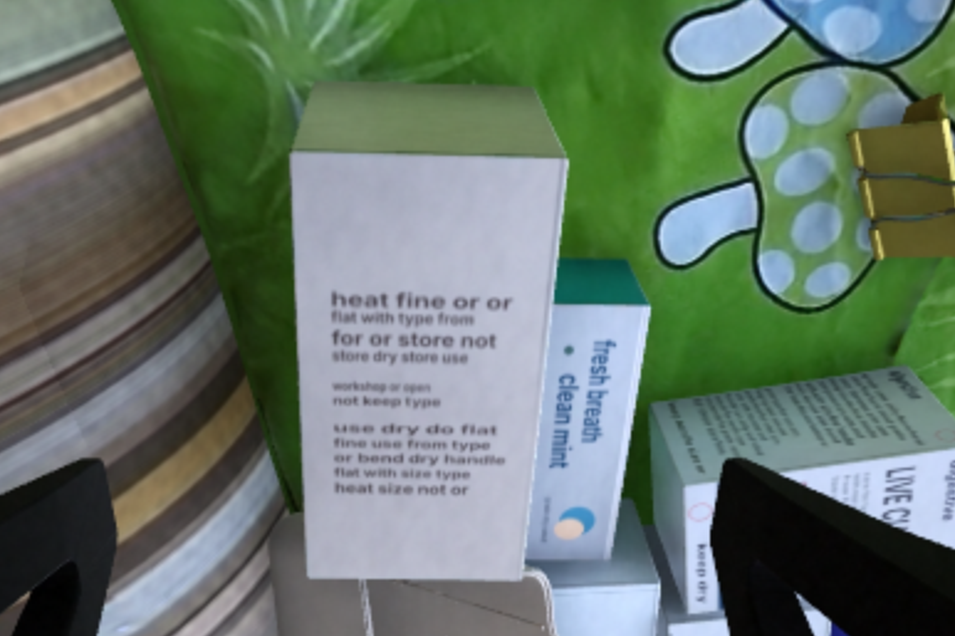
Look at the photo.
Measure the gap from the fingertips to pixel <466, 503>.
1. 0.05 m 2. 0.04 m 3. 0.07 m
3. 0.07 m
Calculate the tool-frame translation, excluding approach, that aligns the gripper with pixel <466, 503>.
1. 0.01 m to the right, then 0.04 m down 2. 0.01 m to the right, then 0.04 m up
1. 0.01 m to the right, then 0.04 m down
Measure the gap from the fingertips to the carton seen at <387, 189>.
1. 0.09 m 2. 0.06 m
2. 0.06 m
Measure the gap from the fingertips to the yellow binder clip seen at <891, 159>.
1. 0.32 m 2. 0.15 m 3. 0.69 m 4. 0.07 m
2. 0.15 m
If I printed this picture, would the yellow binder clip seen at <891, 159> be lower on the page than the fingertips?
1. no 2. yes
1. no
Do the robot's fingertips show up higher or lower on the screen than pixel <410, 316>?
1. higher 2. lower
2. lower
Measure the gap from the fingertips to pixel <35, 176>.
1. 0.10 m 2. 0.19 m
1. 0.10 m
